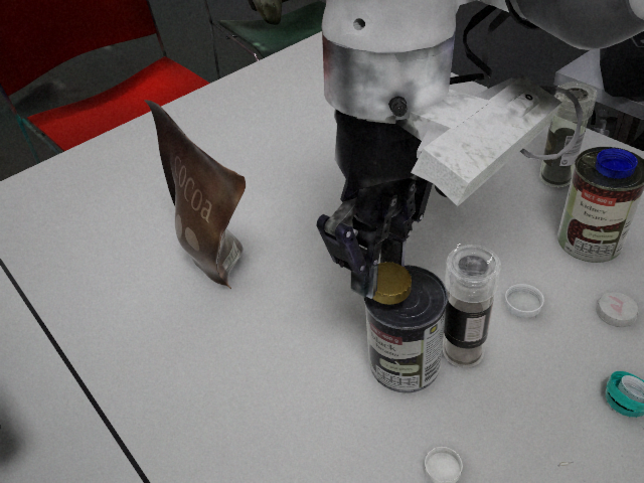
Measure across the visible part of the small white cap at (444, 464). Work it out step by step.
Physical span ≈ 3.3 cm
Edge pixels: (424, 464), (462, 464)
Apparent span = 462 - 424 = 38 px
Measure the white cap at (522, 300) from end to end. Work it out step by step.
Physical span ≈ 4.0 cm
Edge pixels: (505, 297), (543, 304)
Apparent span = √((543 - 505)² + (304 - 297)²) = 39 px
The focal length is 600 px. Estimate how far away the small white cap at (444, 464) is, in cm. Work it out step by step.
Distance = focal length · physical span / apparent span = 600 · 3.3 / 38 = 52.1 cm
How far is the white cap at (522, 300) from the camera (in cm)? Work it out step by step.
Distance = focal length · physical span / apparent span = 600 · 4.0 / 39 = 61.5 cm
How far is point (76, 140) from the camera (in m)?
1.498
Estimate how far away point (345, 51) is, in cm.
37.4
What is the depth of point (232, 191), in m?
0.603
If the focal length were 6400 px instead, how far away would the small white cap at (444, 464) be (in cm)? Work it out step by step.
Distance = focal length · physical span / apparent span = 6400 · 3.3 / 38 = 555.8 cm
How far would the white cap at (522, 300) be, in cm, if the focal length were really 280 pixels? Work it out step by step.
Distance = focal length · physical span / apparent span = 280 · 4.0 / 39 = 28.7 cm
